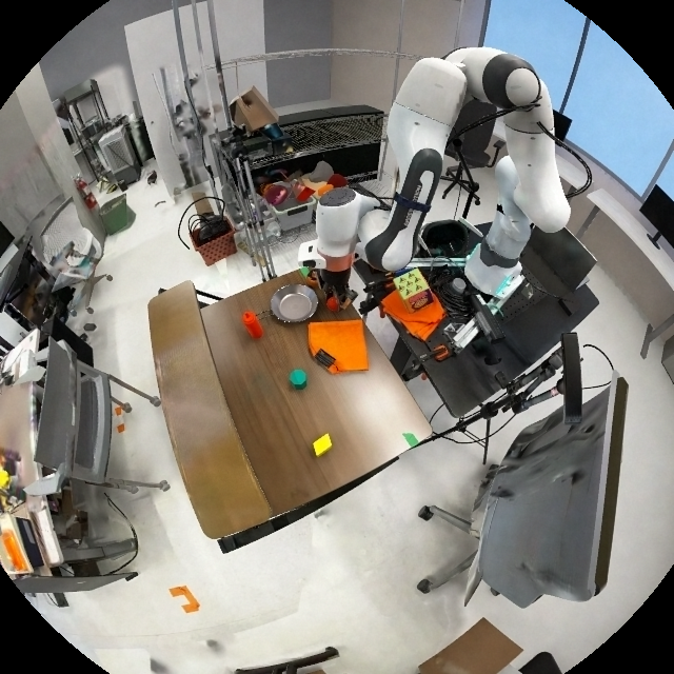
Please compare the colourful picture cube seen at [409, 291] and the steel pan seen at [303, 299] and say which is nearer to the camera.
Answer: the colourful picture cube
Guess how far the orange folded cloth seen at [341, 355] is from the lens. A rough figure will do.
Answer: 0.71 m
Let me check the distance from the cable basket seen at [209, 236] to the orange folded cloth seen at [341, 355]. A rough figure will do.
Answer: 1.46 m
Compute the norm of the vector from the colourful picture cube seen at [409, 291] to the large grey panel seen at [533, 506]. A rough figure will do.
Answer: 0.64 m
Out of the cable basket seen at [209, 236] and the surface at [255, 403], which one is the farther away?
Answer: the cable basket seen at [209, 236]
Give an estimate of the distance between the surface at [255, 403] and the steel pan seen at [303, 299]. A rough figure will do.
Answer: 0.33 m
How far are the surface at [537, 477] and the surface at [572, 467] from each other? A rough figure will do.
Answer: 0.16 m
